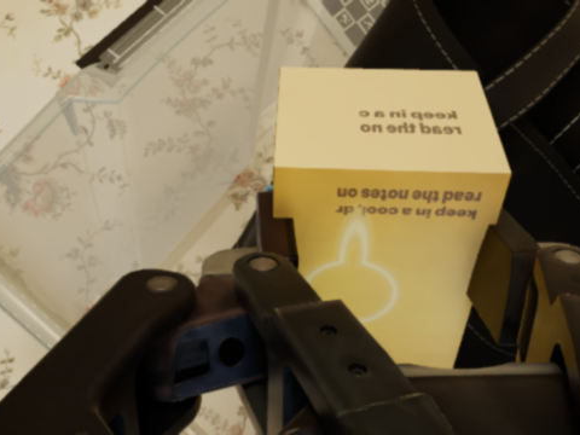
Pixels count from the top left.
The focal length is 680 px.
### Compare the point at <110, 27> with the point at <279, 270>: which one is closer to the camera?
The point at <279, 270>.

### So how much further back is the point at <323, 279> than the point at <579, 369>, then? Round it.
3 in.

### Give me the range from the camera to the point at <28, 392>. Round it.
4 in.

### Of the point at <202, 357> and the point at <119, 5>, is the latter farther from the camera? (Y/N)
Y.

